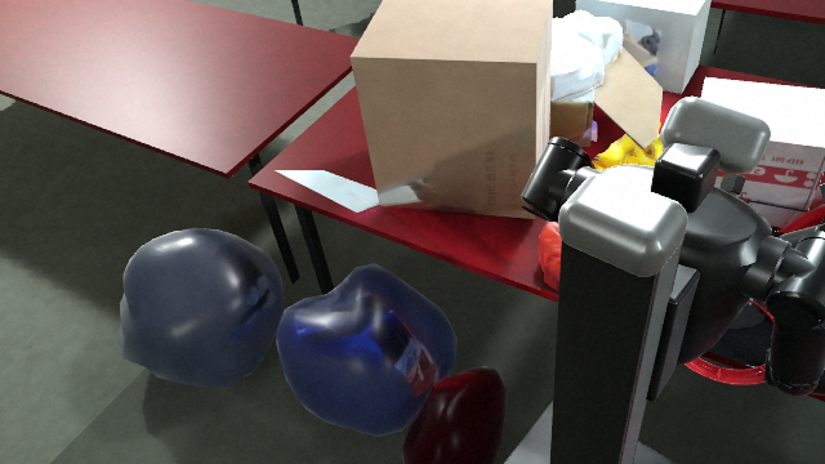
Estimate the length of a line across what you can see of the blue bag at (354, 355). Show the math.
Real span ≈ 52.9 cm
Opposite edges: (310, 412), (410, 286)
Span in pixels = sqrt((410 - 310)^2 + (412 - 286)^2) = 161 px
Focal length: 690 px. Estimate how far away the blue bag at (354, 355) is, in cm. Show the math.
Depth = focal length * real span / span in pixels = 690 * 52.9 / 161 = 226.7 cm
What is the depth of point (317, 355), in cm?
218.3
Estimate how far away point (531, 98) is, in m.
1.743
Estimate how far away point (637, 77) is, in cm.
219.2
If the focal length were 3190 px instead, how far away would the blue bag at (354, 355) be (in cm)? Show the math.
Depth = focal length * real span / span in pixels = 3190 * 52.9 / 161 = 1048.1 cm
